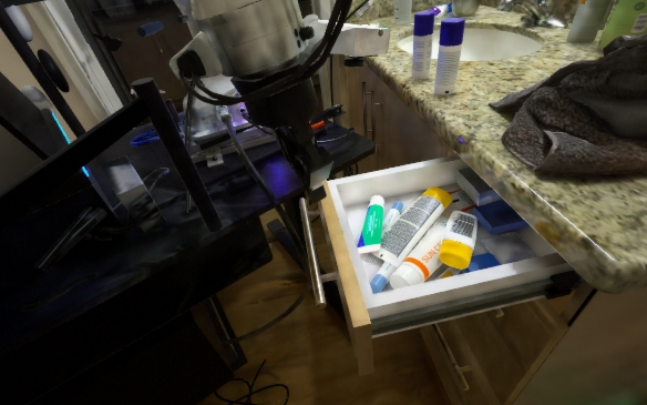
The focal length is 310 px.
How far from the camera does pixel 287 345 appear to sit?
1.090 m

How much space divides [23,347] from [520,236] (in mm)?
757

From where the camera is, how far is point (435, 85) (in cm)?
55.6

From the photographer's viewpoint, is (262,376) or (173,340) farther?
(262,376)

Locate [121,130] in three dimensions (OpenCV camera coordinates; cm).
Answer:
(-23.4, -8.4, 35.3)

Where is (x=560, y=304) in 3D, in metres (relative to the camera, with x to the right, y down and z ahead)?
(0.516, 0.222, 0.668)

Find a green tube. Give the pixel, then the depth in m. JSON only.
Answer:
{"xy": [370, 223], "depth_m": 0.475}

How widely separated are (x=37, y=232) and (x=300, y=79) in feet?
1.652

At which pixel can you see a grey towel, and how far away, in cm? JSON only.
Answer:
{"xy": [601, 107], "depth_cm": 34.9}

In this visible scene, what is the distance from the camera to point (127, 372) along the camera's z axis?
650 millimetres

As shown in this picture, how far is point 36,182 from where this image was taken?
28.8 centimetres

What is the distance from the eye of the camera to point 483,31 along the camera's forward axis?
3.138 ft

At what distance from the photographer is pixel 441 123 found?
49.3 centimetres

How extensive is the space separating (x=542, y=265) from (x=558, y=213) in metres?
0.071

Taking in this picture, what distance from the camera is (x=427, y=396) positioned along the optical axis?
3.020 ft

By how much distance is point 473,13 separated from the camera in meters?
1.002

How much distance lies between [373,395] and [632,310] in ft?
2.467

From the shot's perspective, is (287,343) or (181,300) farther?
(287,343)

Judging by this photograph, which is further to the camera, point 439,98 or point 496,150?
point 439,98
